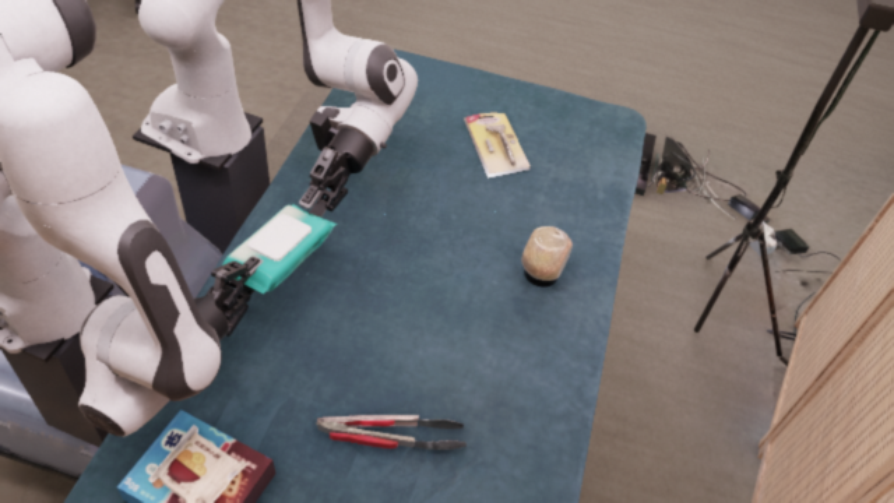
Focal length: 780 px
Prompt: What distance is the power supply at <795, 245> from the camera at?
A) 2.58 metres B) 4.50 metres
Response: A)

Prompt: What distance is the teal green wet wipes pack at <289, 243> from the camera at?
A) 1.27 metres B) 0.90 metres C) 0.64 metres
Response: A)

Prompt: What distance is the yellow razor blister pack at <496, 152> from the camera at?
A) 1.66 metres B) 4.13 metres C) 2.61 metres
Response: A)

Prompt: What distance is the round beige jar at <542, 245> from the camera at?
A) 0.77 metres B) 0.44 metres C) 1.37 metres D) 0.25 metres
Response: C)

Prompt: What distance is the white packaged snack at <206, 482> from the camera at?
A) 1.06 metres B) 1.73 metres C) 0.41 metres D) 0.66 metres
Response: A)

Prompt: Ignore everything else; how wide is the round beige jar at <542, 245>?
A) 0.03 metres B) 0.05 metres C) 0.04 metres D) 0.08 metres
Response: D)

